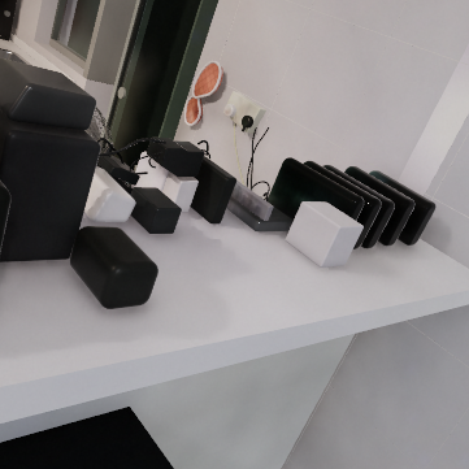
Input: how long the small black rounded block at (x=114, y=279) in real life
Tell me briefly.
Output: Roughly 4.1 in.
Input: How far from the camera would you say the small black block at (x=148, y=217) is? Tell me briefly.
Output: About 29.4 in from the camera.
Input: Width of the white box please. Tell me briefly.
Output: 4.4 in wide.
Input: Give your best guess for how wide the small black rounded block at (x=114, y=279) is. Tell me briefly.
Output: 2.7 in or so.
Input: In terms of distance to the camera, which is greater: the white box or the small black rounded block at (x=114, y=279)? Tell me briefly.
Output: Looks like the white box.
